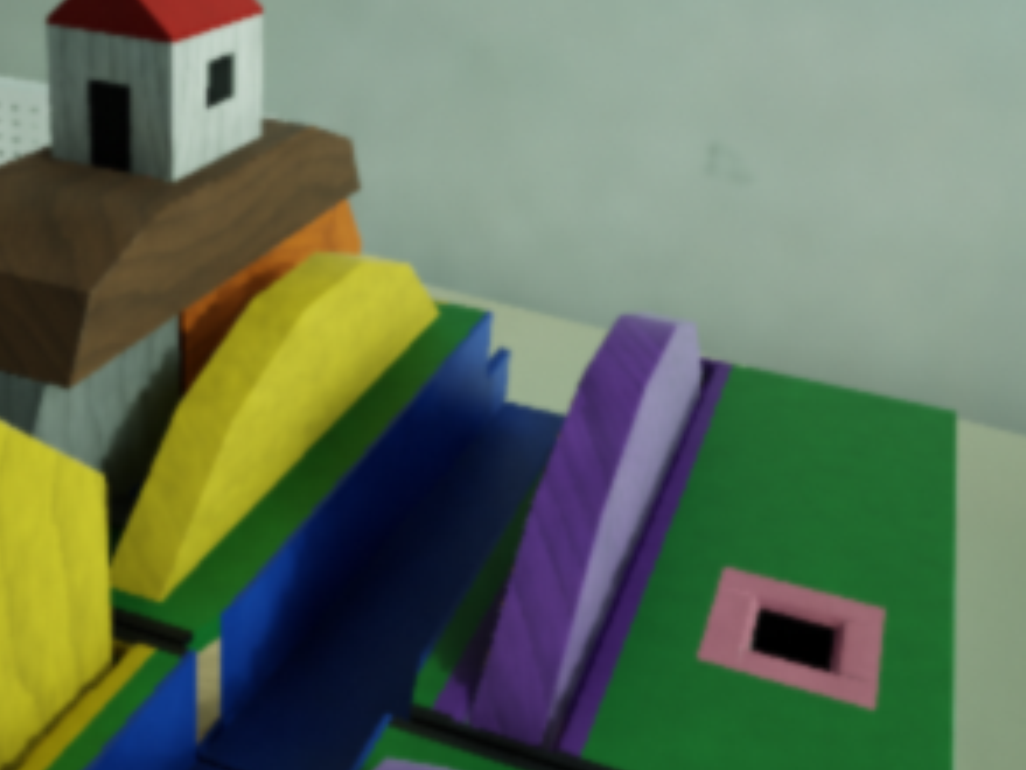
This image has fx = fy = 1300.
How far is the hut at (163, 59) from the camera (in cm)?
22.7
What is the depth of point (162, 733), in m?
0.172
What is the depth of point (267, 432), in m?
0.210
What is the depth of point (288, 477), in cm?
21.9
